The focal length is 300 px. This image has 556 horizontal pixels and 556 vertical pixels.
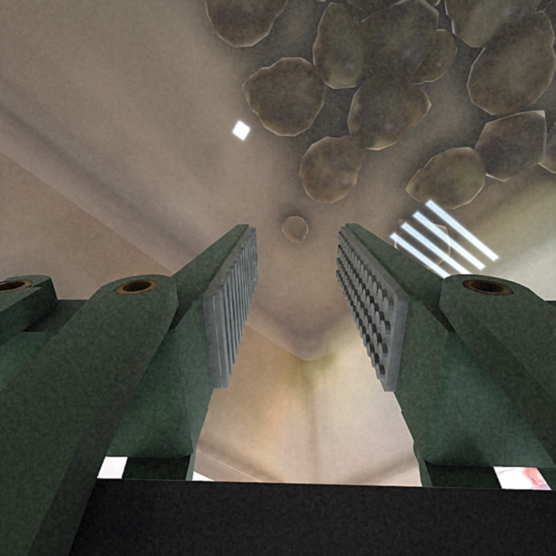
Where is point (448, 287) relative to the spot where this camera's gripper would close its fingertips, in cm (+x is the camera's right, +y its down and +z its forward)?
(1.7, 1.1, -7.7)

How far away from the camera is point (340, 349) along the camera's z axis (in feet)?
0.552

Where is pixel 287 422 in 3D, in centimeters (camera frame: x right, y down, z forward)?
(0.4, 6.7, 14.0)

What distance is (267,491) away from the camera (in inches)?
0.84

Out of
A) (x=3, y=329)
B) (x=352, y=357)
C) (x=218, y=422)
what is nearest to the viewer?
(x=3, y=329)

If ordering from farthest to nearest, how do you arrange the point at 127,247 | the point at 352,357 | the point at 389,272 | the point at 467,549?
1. the point at 352,357
2. the point at 127,247
3. the point at 389,272
4. the point at 467,549

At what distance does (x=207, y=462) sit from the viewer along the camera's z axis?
0.348ft

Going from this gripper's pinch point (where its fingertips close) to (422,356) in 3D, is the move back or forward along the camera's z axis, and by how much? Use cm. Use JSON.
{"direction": "back", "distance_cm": 7.1}

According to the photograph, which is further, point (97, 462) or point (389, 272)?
point (389, 272)

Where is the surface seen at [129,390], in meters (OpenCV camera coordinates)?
(-0.014, 0.011, 0.029)

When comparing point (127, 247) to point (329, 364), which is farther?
point (329, 364)

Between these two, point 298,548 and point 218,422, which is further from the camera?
point 218,422

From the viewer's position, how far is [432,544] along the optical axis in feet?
0.060

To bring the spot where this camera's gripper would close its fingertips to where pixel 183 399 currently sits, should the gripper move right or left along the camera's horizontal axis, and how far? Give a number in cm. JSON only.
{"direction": "left", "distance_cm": 2.2}

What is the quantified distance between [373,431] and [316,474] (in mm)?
30

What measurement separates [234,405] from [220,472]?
0.076ft

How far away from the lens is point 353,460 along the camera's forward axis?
0.405 feet

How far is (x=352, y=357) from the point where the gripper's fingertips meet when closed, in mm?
70

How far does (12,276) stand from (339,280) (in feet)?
0.347

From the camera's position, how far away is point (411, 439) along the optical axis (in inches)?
4.39

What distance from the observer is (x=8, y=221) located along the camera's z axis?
0.335 ft

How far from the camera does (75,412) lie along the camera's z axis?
0.073 ft

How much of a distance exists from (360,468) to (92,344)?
123mm

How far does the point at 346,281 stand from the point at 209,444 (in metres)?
0.073

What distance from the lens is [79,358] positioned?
0.028 m

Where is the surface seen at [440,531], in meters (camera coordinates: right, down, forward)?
(0.010, 0.016, 0.019)

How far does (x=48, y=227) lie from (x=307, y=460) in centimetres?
13.9
